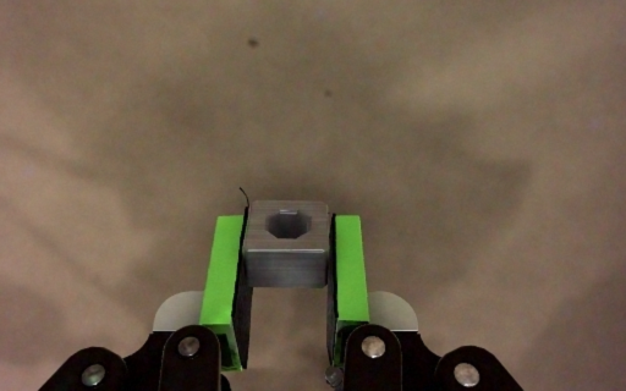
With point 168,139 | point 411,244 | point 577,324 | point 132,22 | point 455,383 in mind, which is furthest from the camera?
point 577,324

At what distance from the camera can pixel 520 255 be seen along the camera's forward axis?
0.593ft

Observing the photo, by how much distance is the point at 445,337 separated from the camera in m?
0.21

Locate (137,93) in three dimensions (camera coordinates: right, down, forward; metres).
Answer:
(-0.053, -0.031, 0.141)

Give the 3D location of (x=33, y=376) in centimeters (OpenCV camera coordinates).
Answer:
(-13.4, 8.7, 22.5)

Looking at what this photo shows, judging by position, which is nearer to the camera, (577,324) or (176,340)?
(176,340)

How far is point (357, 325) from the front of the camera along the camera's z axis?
0.354ft

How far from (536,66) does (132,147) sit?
0.413 feet

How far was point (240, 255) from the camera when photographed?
0.12 meters

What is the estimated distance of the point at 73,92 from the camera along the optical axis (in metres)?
0.14

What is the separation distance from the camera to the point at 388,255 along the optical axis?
180mm

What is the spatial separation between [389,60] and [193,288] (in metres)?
0.12

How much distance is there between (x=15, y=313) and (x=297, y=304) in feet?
0.39

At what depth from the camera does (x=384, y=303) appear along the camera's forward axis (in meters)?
0.11

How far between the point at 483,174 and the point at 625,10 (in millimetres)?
60

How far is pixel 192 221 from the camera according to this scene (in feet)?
0.56

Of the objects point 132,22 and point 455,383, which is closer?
point 455,383

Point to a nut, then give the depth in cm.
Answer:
[272, 258], 11.8 cm
